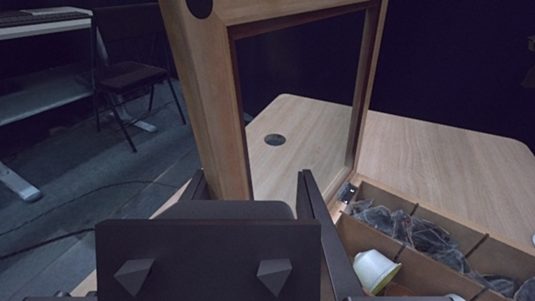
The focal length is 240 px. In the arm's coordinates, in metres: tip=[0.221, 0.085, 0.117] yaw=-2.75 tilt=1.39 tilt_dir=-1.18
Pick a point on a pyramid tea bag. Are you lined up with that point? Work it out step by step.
Pyramid tea bag: pixel (427, 234)
Going straight down, the gripper lands at: (255, 233)
Error right in the picture ≈ 0.187 m
Error up in the picture ≈ 0.065 m
Picture right, in the arm's axes = (cos(yaw), sin(yaw)) = (cos(-2.75), sin(-2.75)) = (-0.924, -0.382)
Picture up, in the arm's axes = (-sin(yaw), cos(yaw)) = (0.382, -0.924)
Move = error right * picture right + error up * picture up = 0.187 * (-0.924, -0.382) + 0.065 * (0.382, -0.924) = (-0.148, -0.131) m
New position = tip + move = (0.221, 0.085) + (-0.148, -0.131) = (0.073, -0.046) m
Length of the move = sqrt((-0.148)^2 + (-0.131)^2) = 0.198 m
Lined up (within 0.02 m)? 0.198 >= 0.02, so no
